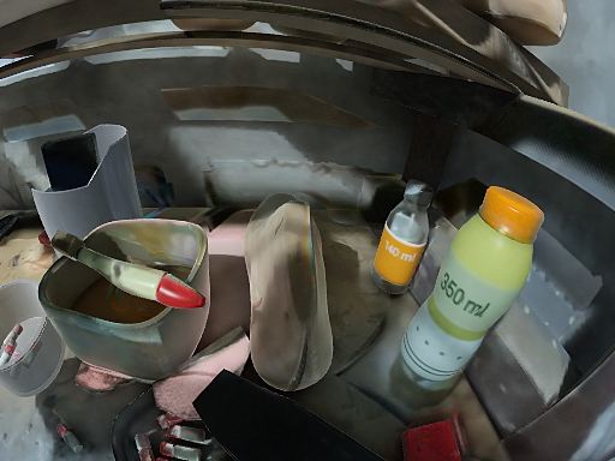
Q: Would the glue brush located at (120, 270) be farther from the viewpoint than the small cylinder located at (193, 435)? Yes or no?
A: Yes.
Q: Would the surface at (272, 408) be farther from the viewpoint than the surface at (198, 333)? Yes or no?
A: No.
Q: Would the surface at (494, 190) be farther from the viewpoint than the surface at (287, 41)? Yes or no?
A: No.
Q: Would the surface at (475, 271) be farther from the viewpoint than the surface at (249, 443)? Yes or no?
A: Yes.
